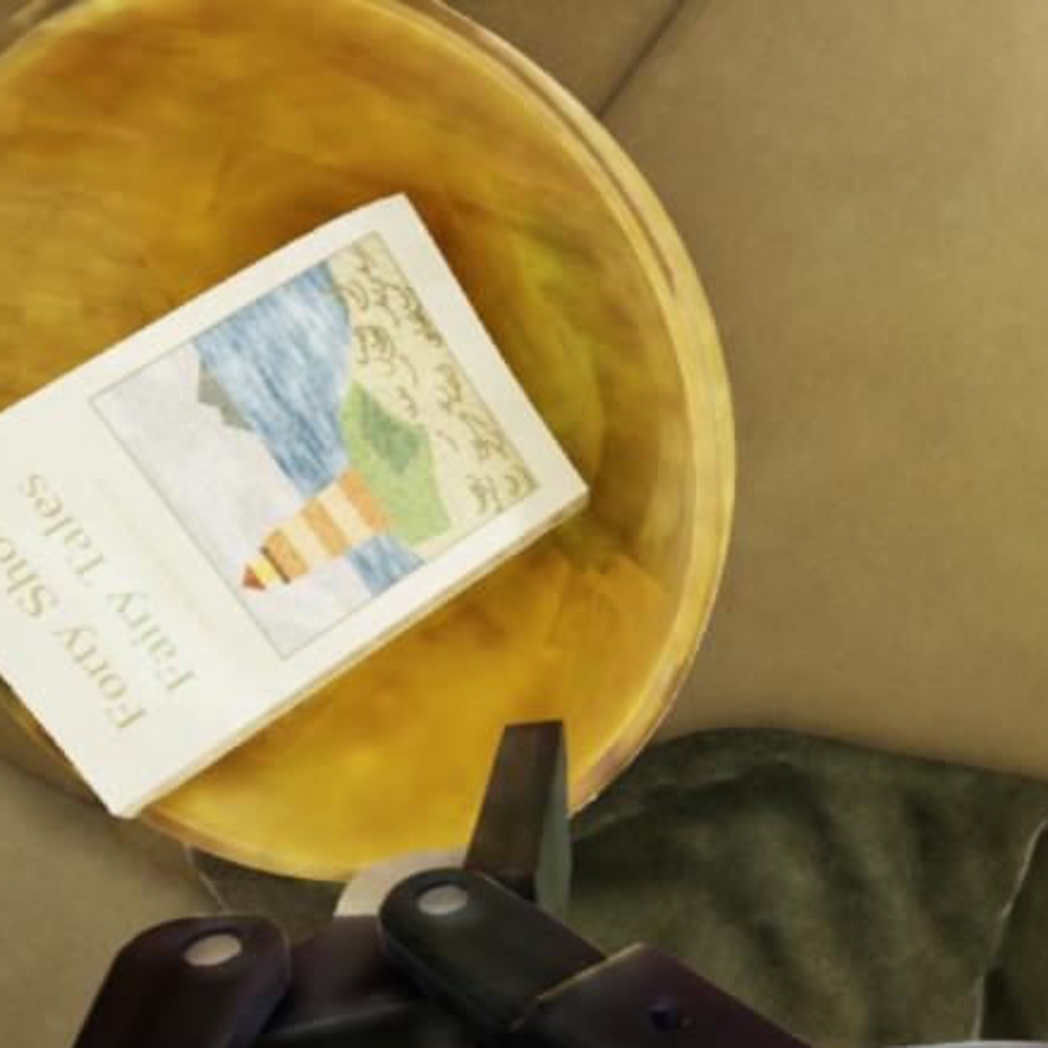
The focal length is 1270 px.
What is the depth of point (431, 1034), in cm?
10.8
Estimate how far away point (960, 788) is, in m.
0.527
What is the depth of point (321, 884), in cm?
51.8
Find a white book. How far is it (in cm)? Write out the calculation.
Location: (326, 419)
Edge pixels: (131, 336), (351, 665)
Apparent size = sqrt((351 - 131)**2 + (665 - 336)**2) = 396 px
Physical size ~ 12.8 cm
Depth = focal length * physical size / apparent size = 1270 * 12.8 / 396 = 41.1 cm
